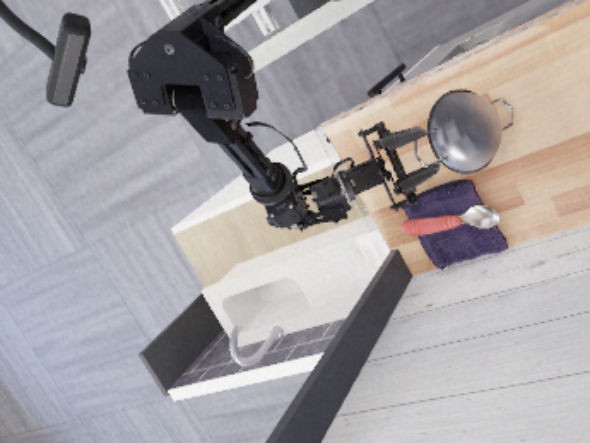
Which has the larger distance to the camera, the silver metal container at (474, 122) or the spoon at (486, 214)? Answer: The spoon
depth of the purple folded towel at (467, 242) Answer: 89.0 centimetres
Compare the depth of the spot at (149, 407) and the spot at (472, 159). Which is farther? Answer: The spot at (149, 407)
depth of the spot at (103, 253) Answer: 213.8 centimetres
